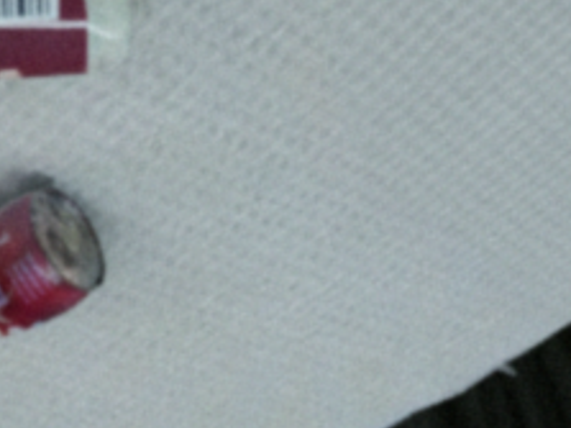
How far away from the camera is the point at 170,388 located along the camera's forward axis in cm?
64.5

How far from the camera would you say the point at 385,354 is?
0.657 meters

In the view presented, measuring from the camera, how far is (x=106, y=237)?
54.3cm

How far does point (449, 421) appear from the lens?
1.128 metres

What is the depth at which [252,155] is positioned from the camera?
20.42 inches

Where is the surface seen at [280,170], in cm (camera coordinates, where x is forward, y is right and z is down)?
(53.0, -0.2, -2.0)

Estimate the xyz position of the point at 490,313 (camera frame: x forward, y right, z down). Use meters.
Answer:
(0.648, 0.112, 0.054)

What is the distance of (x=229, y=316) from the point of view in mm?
603

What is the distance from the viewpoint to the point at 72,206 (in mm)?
517

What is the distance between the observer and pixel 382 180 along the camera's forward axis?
0.548 metres
